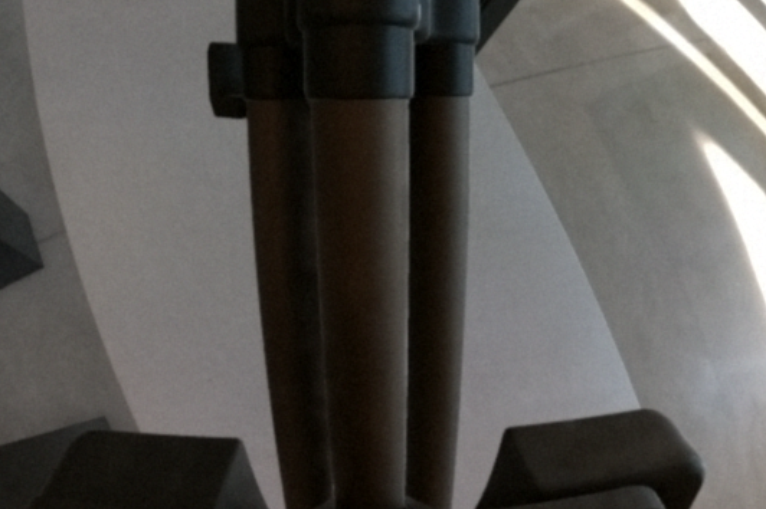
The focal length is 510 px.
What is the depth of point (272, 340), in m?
0.141
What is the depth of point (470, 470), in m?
0.391
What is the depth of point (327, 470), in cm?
16.3
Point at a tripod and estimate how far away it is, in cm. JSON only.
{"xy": [357, 239], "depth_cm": 9.4}
